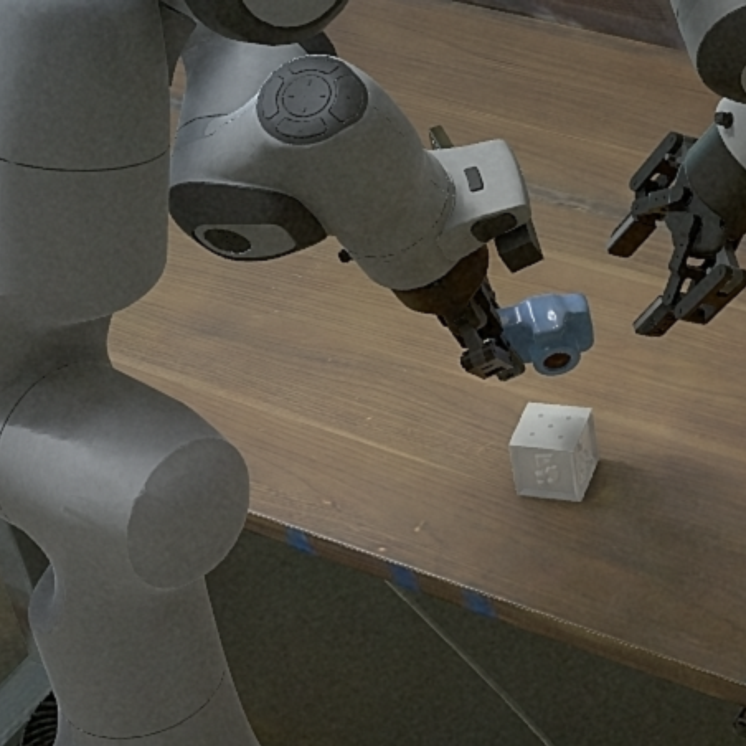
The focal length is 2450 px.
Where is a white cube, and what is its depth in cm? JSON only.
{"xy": [565, 467], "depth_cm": 189.8}
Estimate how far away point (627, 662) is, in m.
1.80
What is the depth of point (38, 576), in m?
2.96
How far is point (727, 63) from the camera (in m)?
1.56
